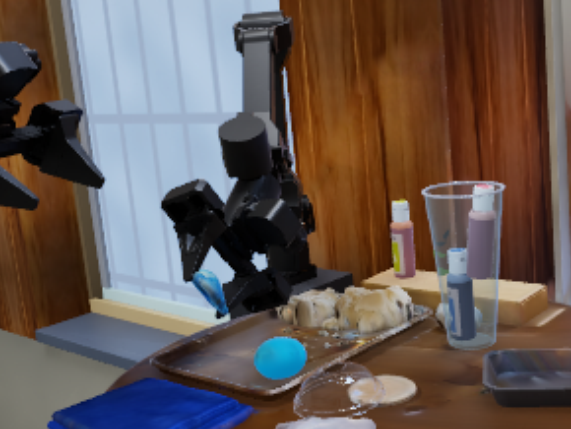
Q: Which is closer to where the photo was taken from, the grey plastic container at (x=524, y=384) or the spot at (x=40, y=357)?
A) the spot at (x=40, y=357)
B) the grey plastic container at (x=524, y=384)
A: B
Q: Please tell me the depth of the blue cloth at (x=119, y=422) as seen from the camera.
A) 1455 mm
B) 501 mm
C) 854 mm
D) 294 mm
A: C
Q: What depth does the camera see the spot at (x=8, y=168) at?
A) 3517 mm
B) 2226 mm
A: B
Q: depth of the small bottle at (x=406, y=256)
A) 758 mm
B) 1173 mm
A: B
Q: camera-to-spot at (x=245, y=95) minus camera-to-spot at (x=245, y=233)?
A) 155 mm
B) 272 mm
C) 88 mm
A: A
Q: i need the depth for the spot at (x=89, y=199)
A) 2343 mm
B) 3356 mm
A: A
